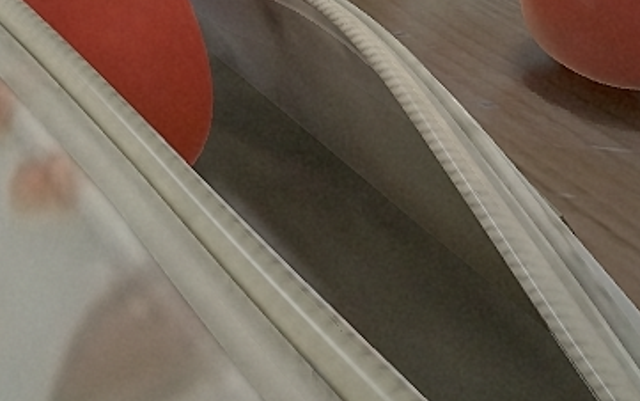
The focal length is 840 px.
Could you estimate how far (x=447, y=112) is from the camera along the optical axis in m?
0.09

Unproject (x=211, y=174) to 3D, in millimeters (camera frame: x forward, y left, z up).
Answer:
(148, 19, 5)

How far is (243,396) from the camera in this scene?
0.05 meters

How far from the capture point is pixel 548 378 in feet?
0.38

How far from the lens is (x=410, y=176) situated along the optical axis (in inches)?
5.14

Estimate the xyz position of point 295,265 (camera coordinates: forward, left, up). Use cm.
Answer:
(12.8, 0.4, -1.0)

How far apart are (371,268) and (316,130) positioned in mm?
36

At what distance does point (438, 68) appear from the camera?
0.21m

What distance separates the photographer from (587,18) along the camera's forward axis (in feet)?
0.62

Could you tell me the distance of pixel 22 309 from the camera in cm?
5.8

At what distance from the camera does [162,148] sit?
2.51 inches

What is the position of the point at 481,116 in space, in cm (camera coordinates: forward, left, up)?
(19.1, -3.5, 1.9)

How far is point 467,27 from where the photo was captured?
0.25 meters
